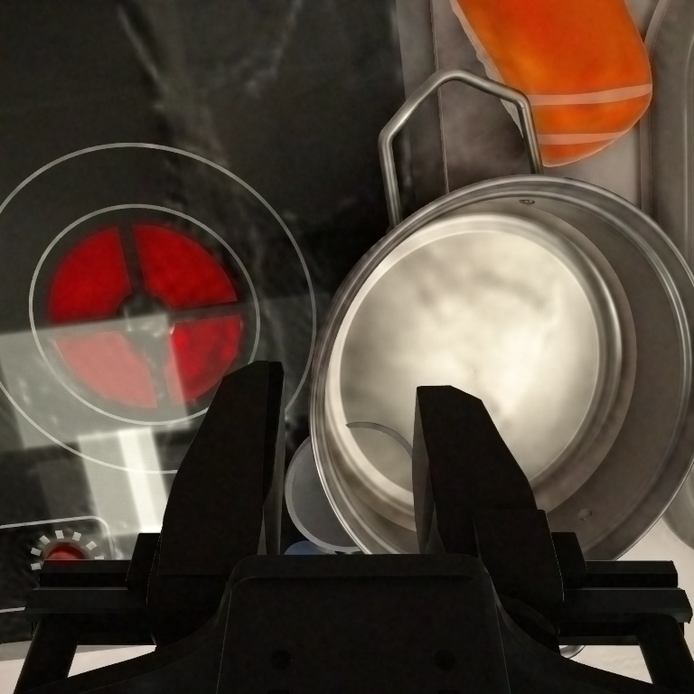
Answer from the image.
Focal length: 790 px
Along the camera's viewing axis, the point at (179, 398) is 8.5 inches out.
Looking at the point at (79, 75) and the point at (434, 616), what sits nearer the lens is the point at (434, 616).
Measured from the camera, the point at (377, 28) is 7.3 inches away.
The distance from the camera to the point at (310, 51) is 7.4 inches.
